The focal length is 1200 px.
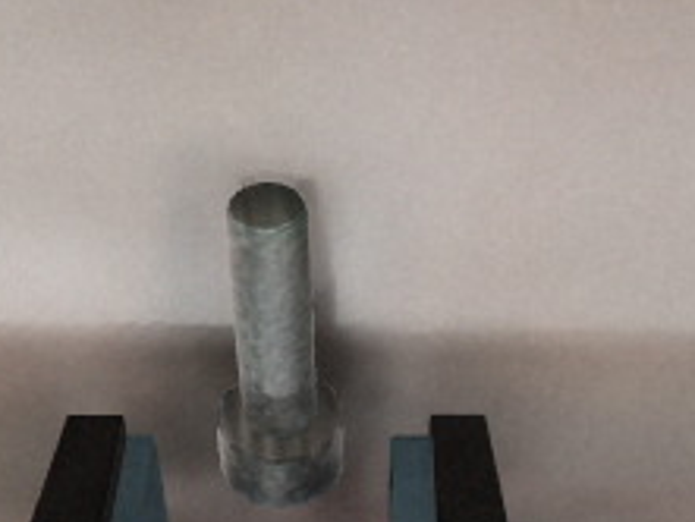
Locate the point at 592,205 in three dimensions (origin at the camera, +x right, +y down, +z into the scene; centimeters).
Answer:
(1.7, -0.4, 8.2)

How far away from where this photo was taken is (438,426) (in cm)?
8.8

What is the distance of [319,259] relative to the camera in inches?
3.38

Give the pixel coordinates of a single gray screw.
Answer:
(290, 448)

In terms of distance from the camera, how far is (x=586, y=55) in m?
0.072

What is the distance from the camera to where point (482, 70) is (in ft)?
0.240

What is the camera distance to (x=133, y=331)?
92 mm

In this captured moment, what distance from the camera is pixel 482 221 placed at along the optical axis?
0.083 metres

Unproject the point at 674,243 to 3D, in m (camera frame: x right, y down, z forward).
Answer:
(0.023, -0.001, 0.084)

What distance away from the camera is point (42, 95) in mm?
75

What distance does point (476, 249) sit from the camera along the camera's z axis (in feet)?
0.279
